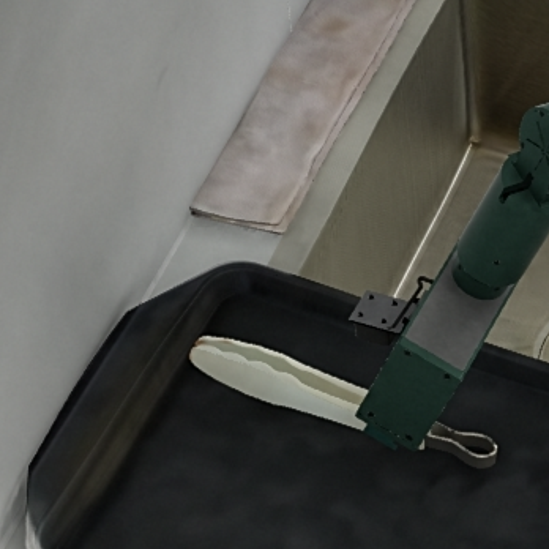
> Checking: how far is the pink cloth at column 360, row 18 from my camera right now?
(A) 6.9 ft (B) 14.6 ft
A
> Estimate how far from the lens the point at column 537, row 392 is.
(A) 6.1 ft (B) 2.8 ft
A
> Depth to the point at column 497, row 261, please.
(A) 10.4 ft (B) 20.0 ft (C) 5.4 ft
C
> How far back from the lens is the point at column 160, row 215?
(A) 1.4 ft (B) 3.9 ft (C) 2.3 ft (D) 6.4 ft
D
> distance from camera to the point at column 131, row 434?
(A) 6.1 ft (B) 3.1 ft (C) 1.6 ft
A
> I want to know how far the point at column 404, row 245 is from the camera.
(A) 7.1 ft (B) 4.1 ft
A
